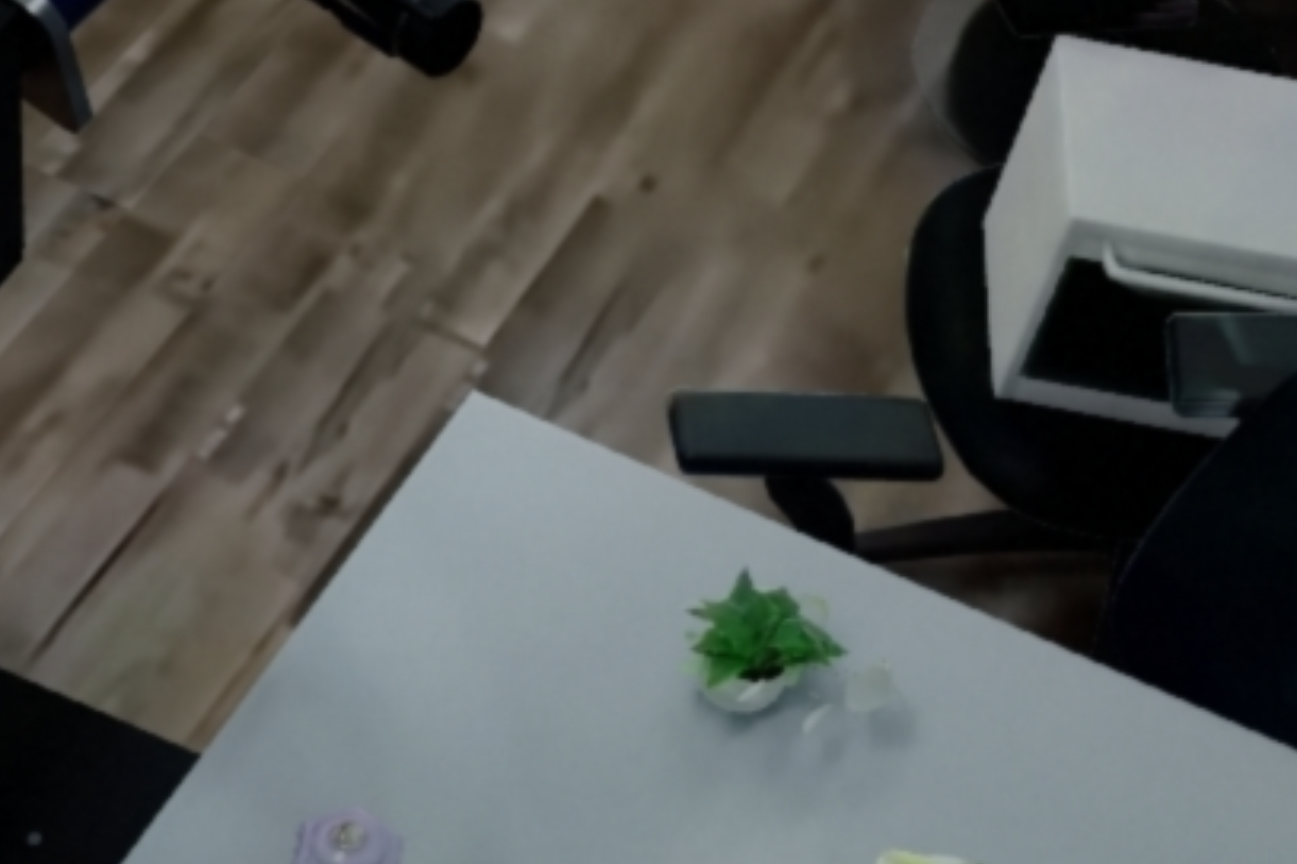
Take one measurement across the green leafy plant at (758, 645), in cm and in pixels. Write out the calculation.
True span ≈ 8.6 cm
Opposite edges: (729, 593), (781, 688)
Apparent span = √((781 − 729)² + (688 − 593)²) = 108 px
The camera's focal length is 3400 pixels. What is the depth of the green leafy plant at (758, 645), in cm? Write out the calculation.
Distance = focal length × true span ÷ apparent span = 3400 × 8.6 ÷ 108 = 270.7 cm
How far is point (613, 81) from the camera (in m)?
4.265
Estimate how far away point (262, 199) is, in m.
4.037
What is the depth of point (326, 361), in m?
3.867
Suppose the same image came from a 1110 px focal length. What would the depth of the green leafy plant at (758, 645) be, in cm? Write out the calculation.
Distance = focal length × true span ÷ apparent span = 1110 × 8.6 ÷ 108 = 88.4 cm
